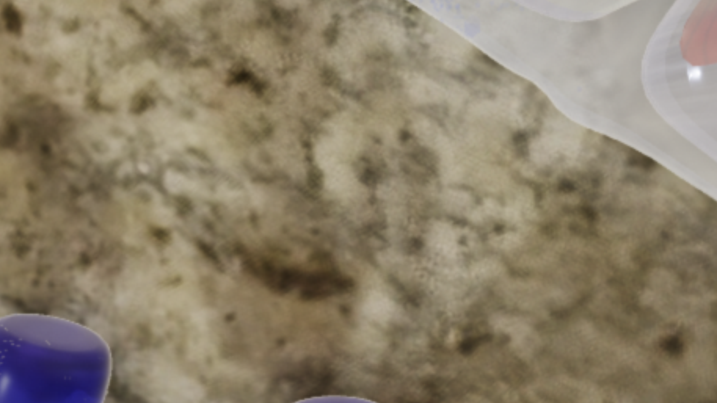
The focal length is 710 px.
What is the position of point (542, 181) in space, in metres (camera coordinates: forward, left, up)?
(0.194, -0.049, 0.006)

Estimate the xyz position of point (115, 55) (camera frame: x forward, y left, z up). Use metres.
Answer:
(0.184, 0.065, 0.039)

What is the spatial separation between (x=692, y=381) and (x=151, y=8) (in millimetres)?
176

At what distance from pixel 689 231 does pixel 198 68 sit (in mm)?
138

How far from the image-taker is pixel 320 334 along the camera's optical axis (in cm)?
19.2

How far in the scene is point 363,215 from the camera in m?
0.19

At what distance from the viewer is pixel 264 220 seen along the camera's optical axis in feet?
0.62

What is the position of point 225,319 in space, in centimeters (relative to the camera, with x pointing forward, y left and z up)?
(19.0, 3.6, -3.2)

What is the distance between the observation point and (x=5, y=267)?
0.607ft

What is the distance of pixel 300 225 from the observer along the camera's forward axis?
7.48 inches

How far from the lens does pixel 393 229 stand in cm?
19.2

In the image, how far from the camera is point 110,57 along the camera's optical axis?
0.18m

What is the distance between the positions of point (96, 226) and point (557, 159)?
12.5 centimetres

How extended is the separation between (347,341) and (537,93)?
84mm

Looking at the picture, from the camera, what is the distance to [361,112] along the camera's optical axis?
0.621 ft

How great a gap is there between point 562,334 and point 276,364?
0.08 metres

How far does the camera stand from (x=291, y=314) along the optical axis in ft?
0.63

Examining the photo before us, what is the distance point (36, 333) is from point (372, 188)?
0.09 meters
